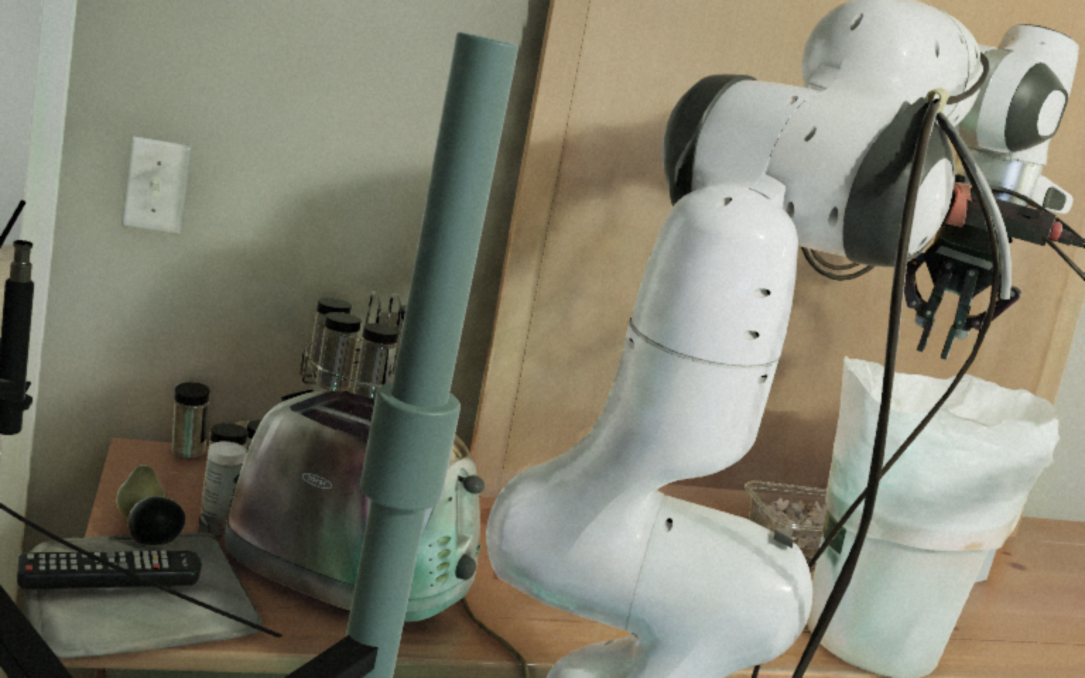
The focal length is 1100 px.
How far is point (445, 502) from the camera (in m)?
1.118
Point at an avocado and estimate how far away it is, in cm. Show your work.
Pixel: (168, 523)
Endpoints: (127, 521), (185, 521)
Span in the image = 185 - 127 = 58 px
Physical span ≈ 5.8 cm
Distance = focal length × physical span / span in the image = 1100 × 5.8 / 58 = 110.0 cm
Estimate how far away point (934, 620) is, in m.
1.239
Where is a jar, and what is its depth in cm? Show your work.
Pixel: (194, 447)
Endpoints: (189, 457), (192, 383)
Span in the image = √((192 - 189)² + (457 - 383)²) = 74 px
Physical span ≈ 9.8 cm
Distance = focal length × physical span / span in the image = 1100 × 9.8 / 74 = 145.7 cm
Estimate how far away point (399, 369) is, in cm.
55.2
